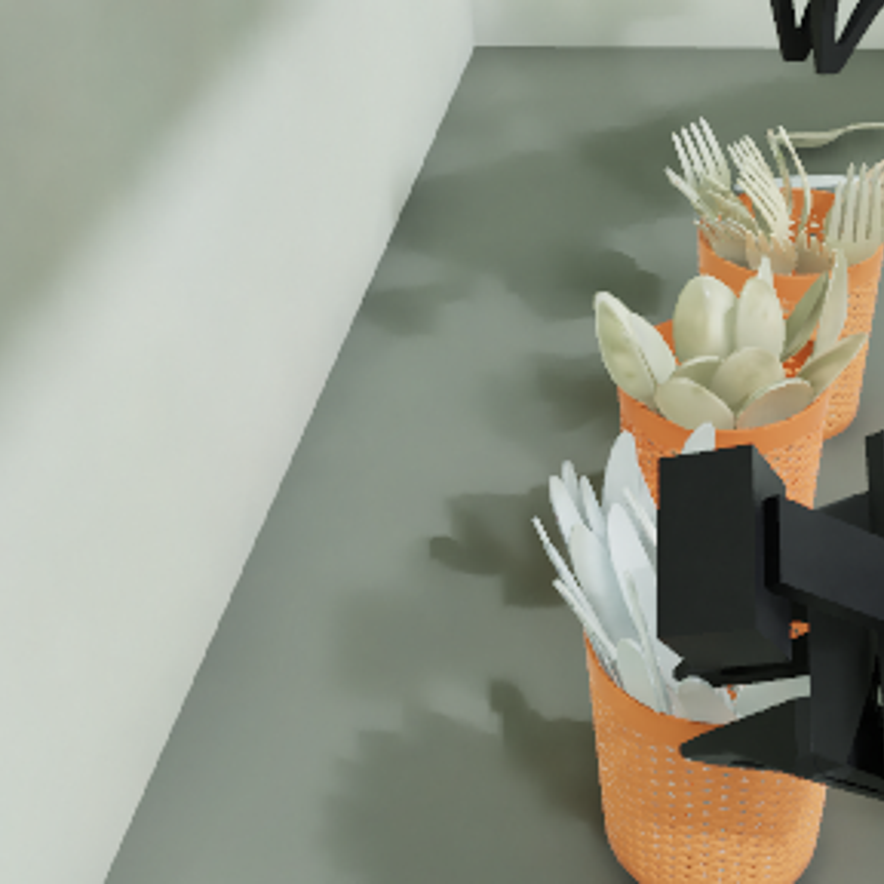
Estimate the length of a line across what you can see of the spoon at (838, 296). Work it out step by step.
True size: about 3.8 cm
Endpoints: (825, 349), (847, 262)
Size in pixels = sqrt((847 - 825)^2 + (349 - 262)^2) = 90 px
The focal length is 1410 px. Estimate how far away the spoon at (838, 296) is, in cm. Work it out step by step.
Depth = focal length * true size / size in pixels = 1410 * 3.8 / 90 = 59.5 cm
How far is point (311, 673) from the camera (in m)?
0.638
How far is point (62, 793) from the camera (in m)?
0.518
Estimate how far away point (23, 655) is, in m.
0.484
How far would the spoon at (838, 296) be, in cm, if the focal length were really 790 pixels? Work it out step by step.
Depth = focal length * true size / size in pixels = 790 * 3.8 / 90 = 33.4 cm
